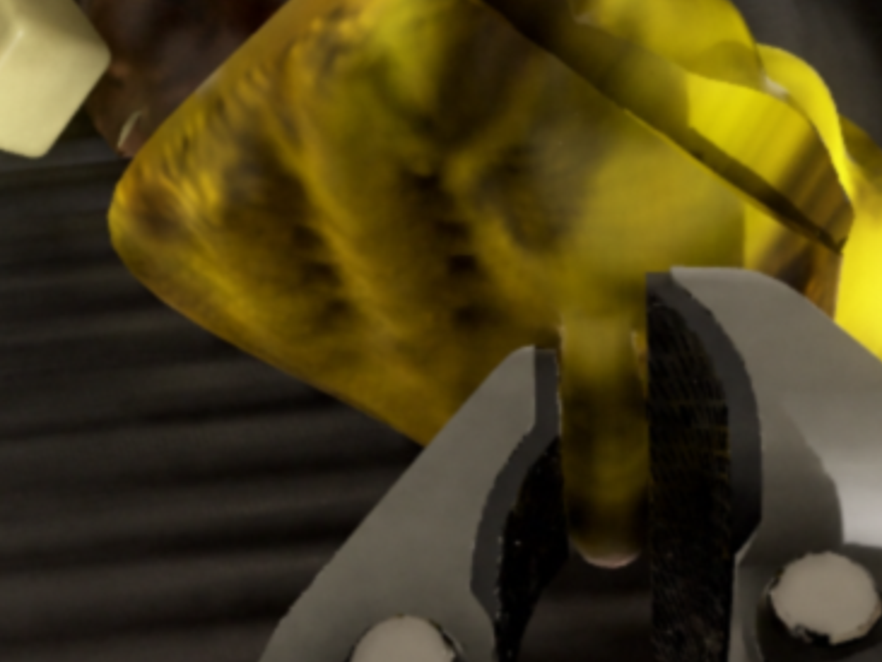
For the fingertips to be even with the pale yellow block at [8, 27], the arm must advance 0.195 metres.
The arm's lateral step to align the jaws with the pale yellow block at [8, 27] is 0.162 metres to the left.
